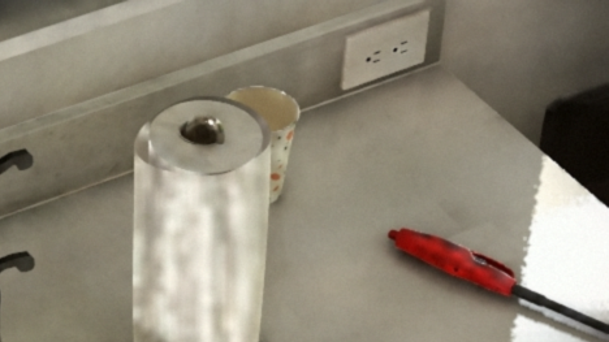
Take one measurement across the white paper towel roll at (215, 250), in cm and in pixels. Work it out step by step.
True size ≈ 13.0 cm
Edge pixels: (132, 247), (266, 252)
Size in the image = √((266 − 132)² + (252 − 247)²) = 134 px
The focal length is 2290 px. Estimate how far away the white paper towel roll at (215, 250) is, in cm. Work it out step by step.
Distance = focal length × true size ÷ size in the image = 2290 × 13.0 ÷ 134 = 222.2 cm
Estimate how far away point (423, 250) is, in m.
2.45
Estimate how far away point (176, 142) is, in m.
2.15
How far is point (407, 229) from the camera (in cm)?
246.7
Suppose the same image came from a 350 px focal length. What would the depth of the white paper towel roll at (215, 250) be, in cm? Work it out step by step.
Distance = focal length × true size ÷ size in the image = 350 × 13.0 ÷ 134 = 34.0 cm
